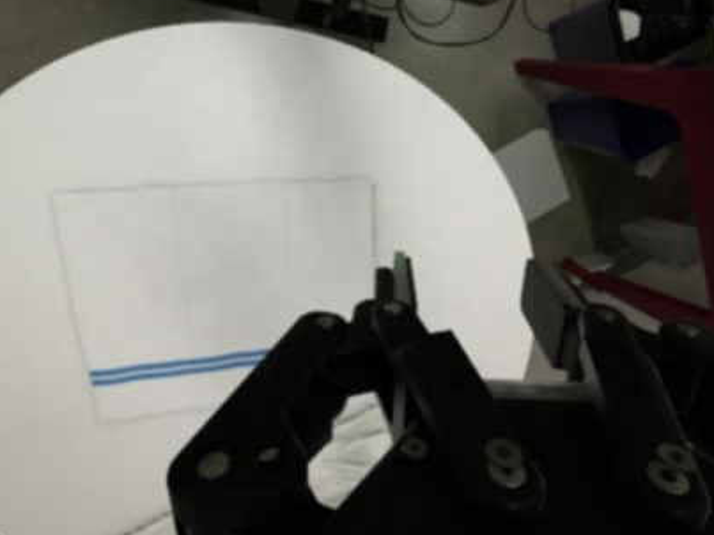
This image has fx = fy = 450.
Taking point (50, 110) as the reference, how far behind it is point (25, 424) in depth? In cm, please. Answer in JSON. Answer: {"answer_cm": 12.9}
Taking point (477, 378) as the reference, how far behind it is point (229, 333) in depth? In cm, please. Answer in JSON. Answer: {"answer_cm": 57.3}
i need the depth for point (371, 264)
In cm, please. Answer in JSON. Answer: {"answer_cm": 67.2}
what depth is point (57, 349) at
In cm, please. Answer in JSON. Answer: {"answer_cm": 63.0}
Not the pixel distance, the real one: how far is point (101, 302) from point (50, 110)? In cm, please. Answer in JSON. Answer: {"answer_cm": 24.7}
